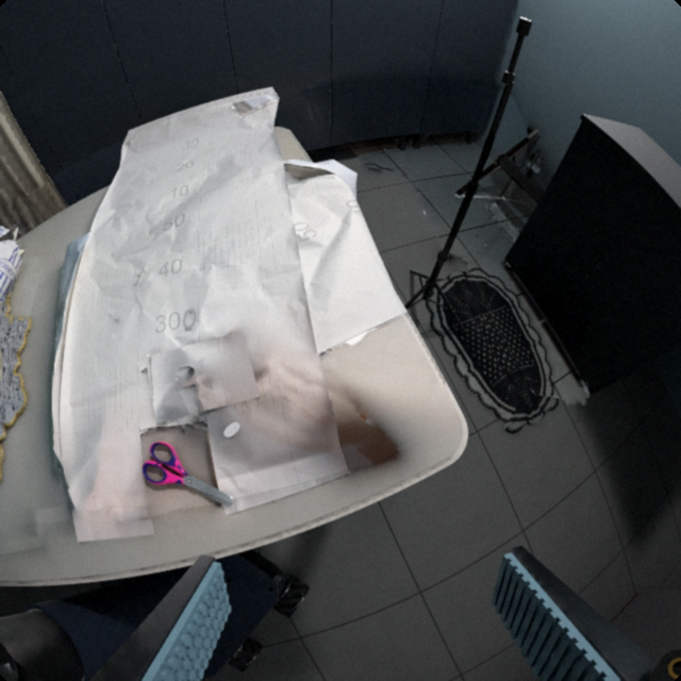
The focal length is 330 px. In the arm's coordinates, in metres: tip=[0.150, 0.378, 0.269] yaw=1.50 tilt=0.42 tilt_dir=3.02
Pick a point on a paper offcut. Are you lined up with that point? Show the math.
Paper offcut: pixel (225, 371)
Going straight down, the gripper lands at: (342, 512)
Gap right in the image ≈ -0.149 m
Gap up in the image ≈ 0.168 m
Image right, in the arm's axes = (cos(yaw), sin(yaw)) = (cos(1.50), sin(1.50)) = (0.071, 0.997)
Image up, in the arm's axes = (-sin(yaw), cos(yaw)) = (-0.997, 0.071)
Move = gap right × image right + gap up × image up = -0.149 × (0.071, 0.997) + 0.168 × (-0.997, 0.071) = (-0.178, -0.137) m
New position = tip + move = (0.150, 0.378) + (-0.178, -0.137) = (-0.028, 0.241) m
Distance to move = √((-0.178)² + (-0.137)²) = 0.225 m
Lined up (within 0.02 m)? 0.225 ≥ 0.02, so no
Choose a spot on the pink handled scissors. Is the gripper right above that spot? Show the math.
Pink handled scissors: pixel (173, 478)
Going straight down, the gripper lands at: (342, 512)
Gap right in the image ≈ -0.202 m
Gap up in the image ≈ 0.027 m
Image right, in the arm's axes = (cos(yaw), sin(yaw)) = (cos(1.50), sin(1.50)) = (0.071, 0.997)
Image up, in the arm's axes = (-sin(yaw), cos(yaw)) = (-0.997, 0.071)
Move = gap right × image right + gap up × image up = -0.202 × (0.071, 0.997) + 0.027 × (-0.997, 0.071) = (-0.041, -0.199) m
New position = tip + move = (0.150, 0.378) + (-0.041, -0.199) = (0.109, 0.179) m
Distance to move = √((-0.041)² + (-0.199)²) = 0.203 m
Lined up (within 0.02 m)? 0.203 ≥ 0.02, so no
